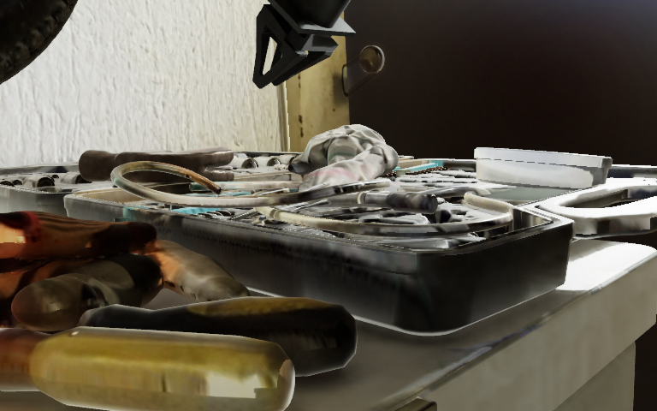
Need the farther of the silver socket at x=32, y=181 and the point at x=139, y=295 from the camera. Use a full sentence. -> Seen from the camera, of the silver socket at x=32, y=181 and the point at x=139, y=295 the further one is the silver socket at x=32, y=181.
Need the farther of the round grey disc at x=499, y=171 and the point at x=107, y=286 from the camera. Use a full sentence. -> Seen from the camera, of the round grey disc at x=499, y=171 and the point at x=107, y=286 the further one is the round grey disc at x=499, y=171.
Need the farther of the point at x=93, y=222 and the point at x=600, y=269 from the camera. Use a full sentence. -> Seen from the camera, of the point at x=93, y=222 and the point at x=600, y=269 the further one is the point at x=600, y=269.
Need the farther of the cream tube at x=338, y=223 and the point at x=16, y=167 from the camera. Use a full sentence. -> Seen from the camera, of the cream tube at x=338, y=223 and the point at x=16, y=167 the further one is the point at x=16, y=167.
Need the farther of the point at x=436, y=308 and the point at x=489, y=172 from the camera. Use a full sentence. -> Seen from the camera, of the point at x=436, y=308 and the point at x=489, y=172 the further one is the point at x=489, y=172.
